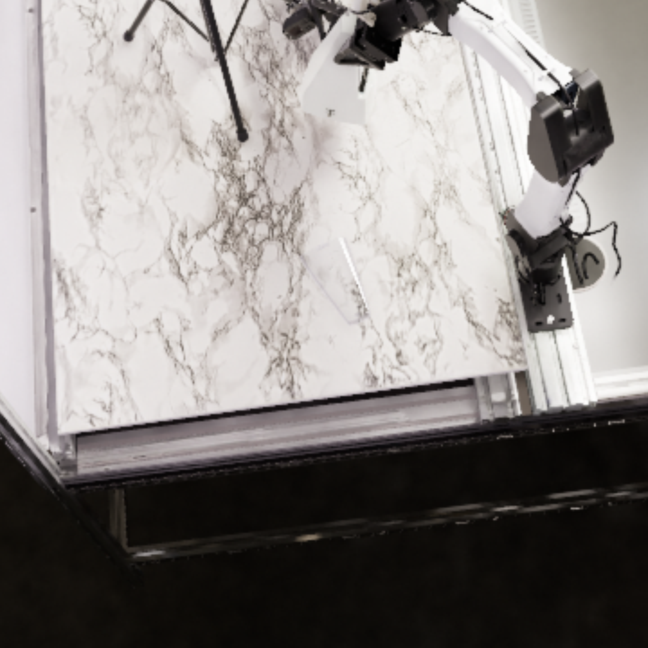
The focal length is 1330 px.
range to the white metronome at (332, 101) = 2.01 meters
point (254, 459) range from camera = 2.03 meters
further back: point (623, 578) or point (60, 265) = point (623, 578)
distance from camera to the clear metronome cover at (326, 272) = 2.04 meters
